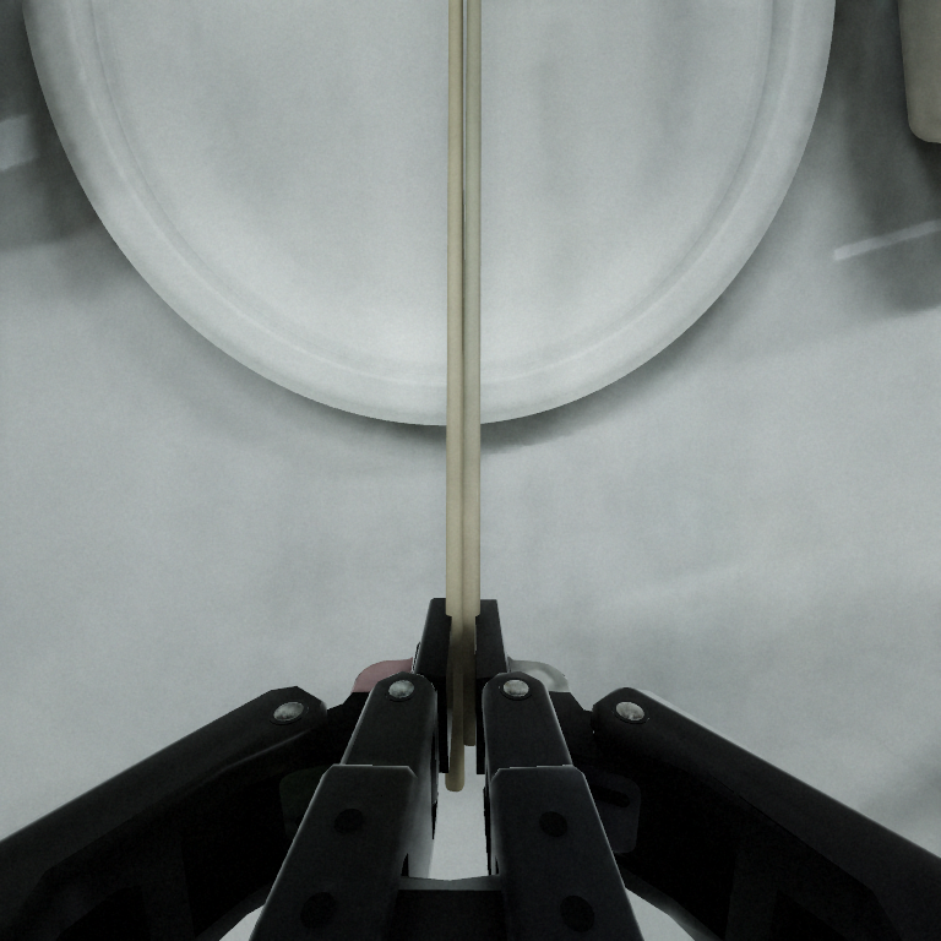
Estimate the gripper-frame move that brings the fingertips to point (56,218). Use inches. Left 5.3in, up 4.8in, forward 1.8in.
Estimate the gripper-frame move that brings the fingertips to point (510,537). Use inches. Right 0.7in, up 0.3in, forward 2.2in.
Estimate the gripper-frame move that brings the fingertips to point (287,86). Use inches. Left 2.2in, up 6.3in, forward 1.8in.
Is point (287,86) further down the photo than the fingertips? No.
